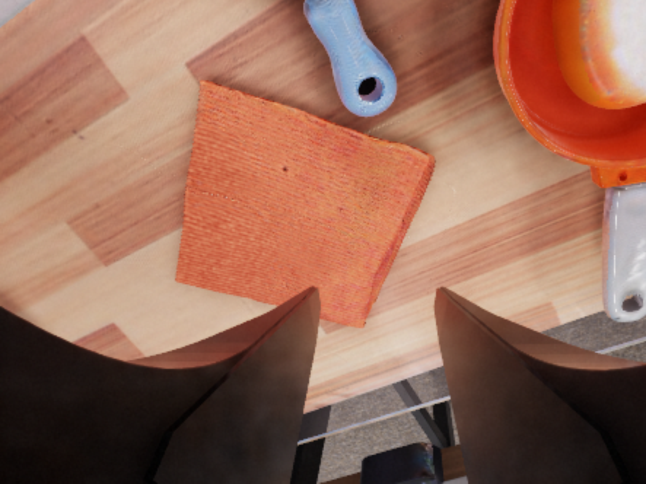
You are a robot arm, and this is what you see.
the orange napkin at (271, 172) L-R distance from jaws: 4.7 centimeters left
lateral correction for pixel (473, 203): Right
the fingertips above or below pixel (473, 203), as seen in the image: Below
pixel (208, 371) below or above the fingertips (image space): Below
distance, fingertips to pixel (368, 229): 4.8 centimeters
